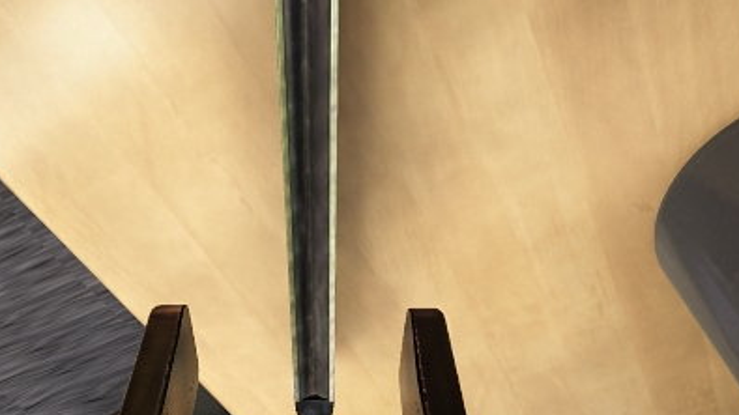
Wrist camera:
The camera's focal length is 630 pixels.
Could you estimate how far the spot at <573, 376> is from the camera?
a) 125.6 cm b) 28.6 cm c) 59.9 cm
b)
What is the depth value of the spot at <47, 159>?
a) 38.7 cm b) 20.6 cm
b)
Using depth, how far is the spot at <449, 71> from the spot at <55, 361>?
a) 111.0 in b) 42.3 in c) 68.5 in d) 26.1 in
c)
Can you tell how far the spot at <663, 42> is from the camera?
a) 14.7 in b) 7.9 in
b)
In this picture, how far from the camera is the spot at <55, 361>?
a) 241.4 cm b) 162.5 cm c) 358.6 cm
b)
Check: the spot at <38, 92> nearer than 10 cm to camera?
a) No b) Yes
a)
